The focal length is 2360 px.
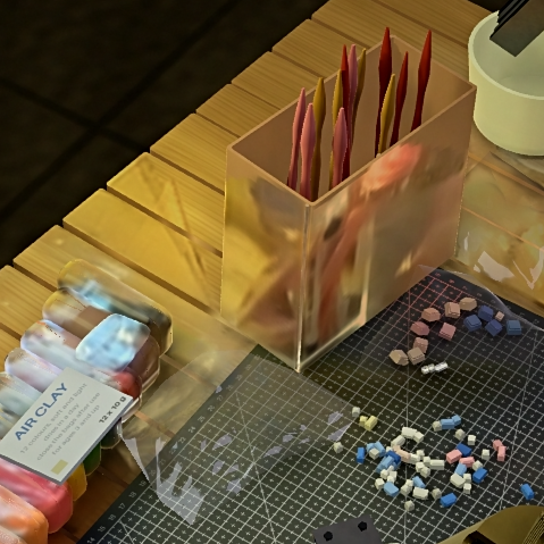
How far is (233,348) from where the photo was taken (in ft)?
4.722

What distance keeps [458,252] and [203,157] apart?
0.183 metres

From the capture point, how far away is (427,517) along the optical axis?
1.348 meters

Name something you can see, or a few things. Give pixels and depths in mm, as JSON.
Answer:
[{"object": "pink modelling tools", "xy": [308, 126], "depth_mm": 1329}, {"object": "empty clear bag", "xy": [186, 466], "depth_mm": 1347}]

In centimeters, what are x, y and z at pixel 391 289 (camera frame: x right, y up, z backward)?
(7.3, -1.0, -145.3)

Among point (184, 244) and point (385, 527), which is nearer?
point (385, 527)

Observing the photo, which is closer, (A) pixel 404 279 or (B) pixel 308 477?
(B) pixel 308 477

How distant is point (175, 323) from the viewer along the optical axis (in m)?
1.452

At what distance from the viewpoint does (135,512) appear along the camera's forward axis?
1341 mm

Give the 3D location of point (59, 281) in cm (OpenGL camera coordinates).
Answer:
(-12.9, -0.6, -143.2)

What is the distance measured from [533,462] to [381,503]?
9.6cm

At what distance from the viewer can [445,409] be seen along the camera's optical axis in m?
1.405

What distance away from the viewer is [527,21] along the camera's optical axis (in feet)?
4.982

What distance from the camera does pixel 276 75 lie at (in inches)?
63.66

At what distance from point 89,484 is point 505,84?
17.29 inches

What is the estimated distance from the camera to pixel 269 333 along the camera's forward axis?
142.0 centimetres

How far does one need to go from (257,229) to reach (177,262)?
0.128 meters

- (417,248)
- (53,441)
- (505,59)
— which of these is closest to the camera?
(53,441)
